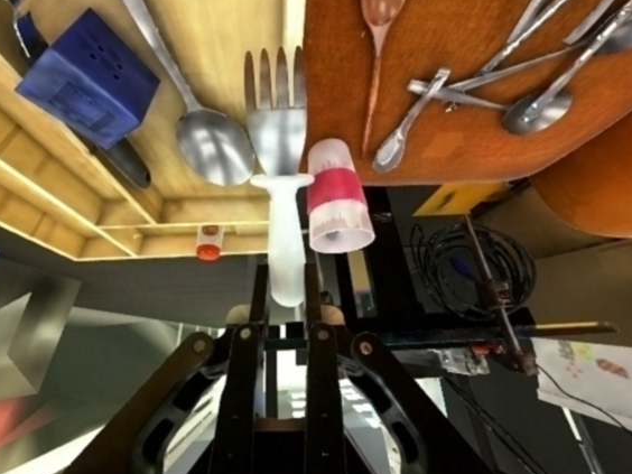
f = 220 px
In the pointing direction, the distance still to close between the jaws and the large silver steel spoon seen at <197, 143> is 109 mm.
With the gripper as reference, the wooden spoon seen at <389, 1> sits to the right.
Relative to the camera, the silver spoon seen at <386, 160> sits at a depth of 374 mm.
